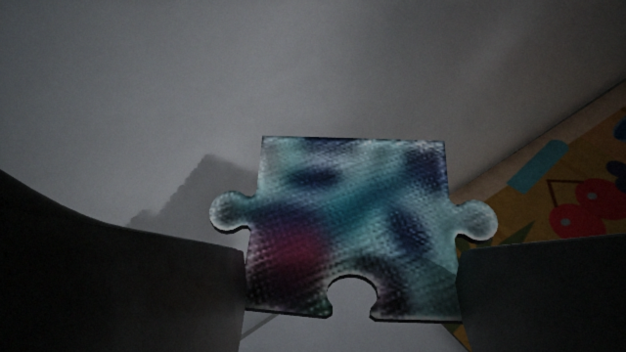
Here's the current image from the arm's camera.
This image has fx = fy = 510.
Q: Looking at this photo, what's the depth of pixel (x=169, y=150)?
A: Roughly 0.139 m.
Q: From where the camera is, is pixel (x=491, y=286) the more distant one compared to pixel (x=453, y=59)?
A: No.
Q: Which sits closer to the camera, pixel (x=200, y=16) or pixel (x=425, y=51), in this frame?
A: Pixel (x=200, y=16).
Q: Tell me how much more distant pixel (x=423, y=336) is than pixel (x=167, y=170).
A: Roughly 0.082 m.
